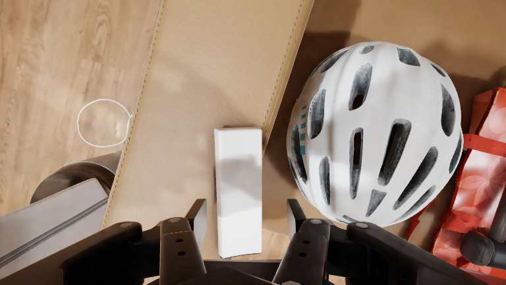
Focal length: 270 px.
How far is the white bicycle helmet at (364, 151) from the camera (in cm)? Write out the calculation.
Physical size ≈ 22.0 cm
Opposite edges: (325, 216), (422, 56)
Size in the image = √((422 - 325)² + (216 - 56)²) = 187 px
Distance = focal length · physical size / size in the image = 270 · 22.0 / 187 = 31.8 cm
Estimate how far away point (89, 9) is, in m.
0.847
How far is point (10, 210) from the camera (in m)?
0.904
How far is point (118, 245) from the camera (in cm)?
10.3
